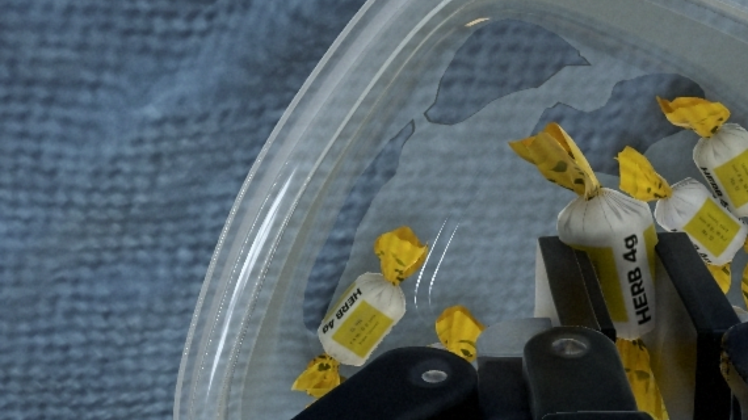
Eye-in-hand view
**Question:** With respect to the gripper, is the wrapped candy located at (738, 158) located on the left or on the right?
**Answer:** right

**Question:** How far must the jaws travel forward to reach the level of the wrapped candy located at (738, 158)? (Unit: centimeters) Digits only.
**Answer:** 8.7

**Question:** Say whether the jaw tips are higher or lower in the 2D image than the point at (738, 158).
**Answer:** lower

